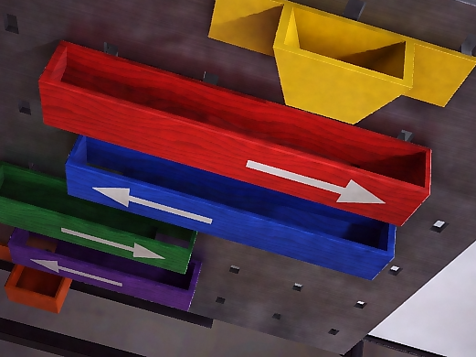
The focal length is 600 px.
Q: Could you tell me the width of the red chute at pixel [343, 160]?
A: I'd say 4.3 centimeters.
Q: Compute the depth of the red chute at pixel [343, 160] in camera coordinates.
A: Close to 31.4 centimeters.
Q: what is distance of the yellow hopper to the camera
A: I'd estimate 22.9 centimeters.
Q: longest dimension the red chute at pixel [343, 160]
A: It's about 19.3 centimeters long.
